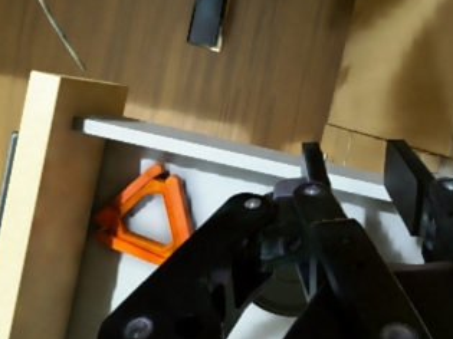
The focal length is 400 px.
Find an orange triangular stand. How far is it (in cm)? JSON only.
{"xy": [118, 234], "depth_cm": 32.4}
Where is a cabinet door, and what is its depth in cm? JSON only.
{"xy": [403, 96], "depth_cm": 44.9}
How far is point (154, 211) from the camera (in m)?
0.334
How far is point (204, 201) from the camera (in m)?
0.333
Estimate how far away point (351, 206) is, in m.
0.333
